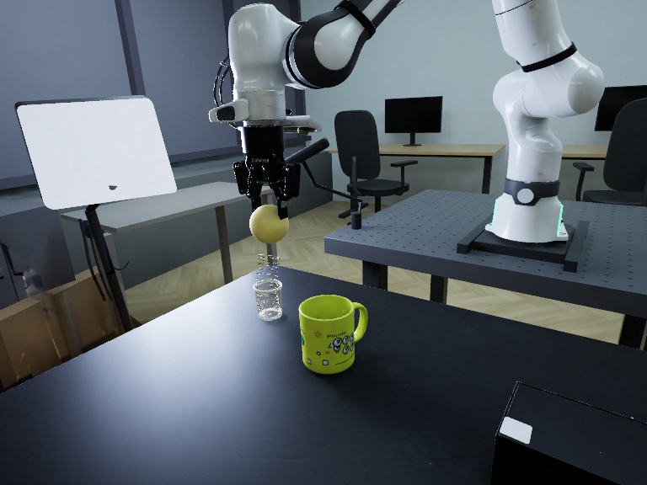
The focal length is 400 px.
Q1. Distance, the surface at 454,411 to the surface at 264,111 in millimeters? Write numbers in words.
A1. five hundred thirty-four millimetres

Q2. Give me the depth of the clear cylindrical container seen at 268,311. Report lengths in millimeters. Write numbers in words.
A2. seven hundred sixty-nine millimetres

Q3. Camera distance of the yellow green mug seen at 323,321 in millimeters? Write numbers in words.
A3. five hundred eighty millimetres

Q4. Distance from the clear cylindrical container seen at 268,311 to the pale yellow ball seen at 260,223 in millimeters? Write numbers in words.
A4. one hundred seventy-four millimetres

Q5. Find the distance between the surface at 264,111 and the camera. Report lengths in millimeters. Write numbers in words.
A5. six hundred fifty-five millimetres

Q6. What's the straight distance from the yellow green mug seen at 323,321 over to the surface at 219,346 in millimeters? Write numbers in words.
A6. two hundred twenty-eight millimetres

